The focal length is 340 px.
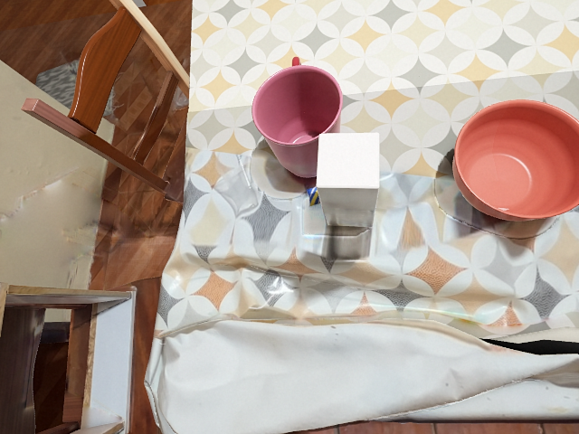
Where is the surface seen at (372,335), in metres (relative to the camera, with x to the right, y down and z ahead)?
(0.118, 0.170, 0.480)

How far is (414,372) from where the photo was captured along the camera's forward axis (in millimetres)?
436

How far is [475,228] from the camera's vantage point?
0.483 meters

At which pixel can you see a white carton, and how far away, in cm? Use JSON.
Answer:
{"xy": [337, 168], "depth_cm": 39.7}

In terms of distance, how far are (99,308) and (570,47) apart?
1.179 m

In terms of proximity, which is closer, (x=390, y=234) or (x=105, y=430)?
(x=390, y=234)

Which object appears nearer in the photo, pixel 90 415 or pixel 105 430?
pixel 105 430

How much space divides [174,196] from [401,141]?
0.683 metres

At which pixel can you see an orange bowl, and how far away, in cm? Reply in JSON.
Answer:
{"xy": [521, 160], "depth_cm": 52.4}

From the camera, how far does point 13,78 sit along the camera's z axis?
44.41 inches

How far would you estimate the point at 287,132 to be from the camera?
0.586 m

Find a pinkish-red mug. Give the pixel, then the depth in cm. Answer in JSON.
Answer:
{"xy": [298, 128], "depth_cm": 59.3}

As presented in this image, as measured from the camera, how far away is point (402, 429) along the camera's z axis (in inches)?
18.06

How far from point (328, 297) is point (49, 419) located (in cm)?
150.6

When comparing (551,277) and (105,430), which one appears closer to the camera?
(551,277)

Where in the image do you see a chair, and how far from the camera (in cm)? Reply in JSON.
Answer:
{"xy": [115, 47], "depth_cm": 73.4}

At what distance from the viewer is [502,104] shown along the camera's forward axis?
0.470 metres

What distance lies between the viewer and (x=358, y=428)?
469 millimetres

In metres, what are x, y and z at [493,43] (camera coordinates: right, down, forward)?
(0.361, -0.306, 0.593)

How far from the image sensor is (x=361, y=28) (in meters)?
0.653

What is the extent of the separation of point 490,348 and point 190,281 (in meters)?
0.433
